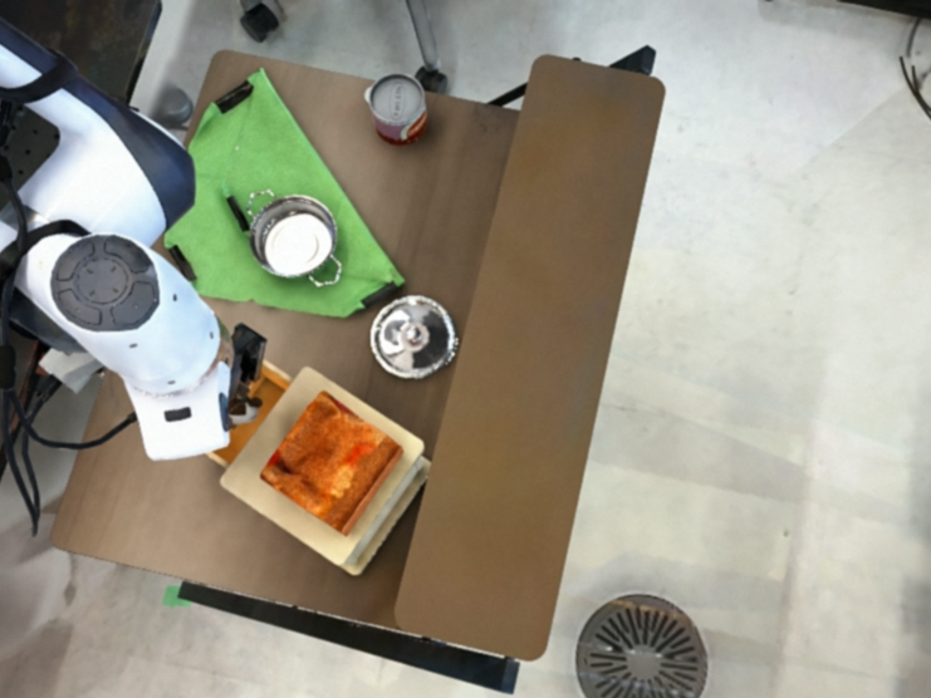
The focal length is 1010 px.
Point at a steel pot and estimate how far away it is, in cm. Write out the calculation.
Location: (295, 224)
Endpoints: (250, 230), (335, 245)
Size in pixels = √((335 - 250)² + (245 - 230)²) = 86 px
Real size ≈ 9.9 cm
Distance = focal length × real size / size in pixels = 1010 × 9.9 / 86 = 116.3 cm
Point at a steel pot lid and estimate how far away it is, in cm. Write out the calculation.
Location: (416, 340)
Endpoints: (383, 367), (444, 307)
Size in pixels = √((444 - 383)² + (367 - 307)²) = 86 px
Real size ≈ 9.8 cm
Distance = focal length × real size / size in pixels = 1010 × 9.8 / 86 = 115.1 cm
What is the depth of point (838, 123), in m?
1.996
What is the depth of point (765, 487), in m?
1.821
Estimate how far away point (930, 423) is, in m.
1.849
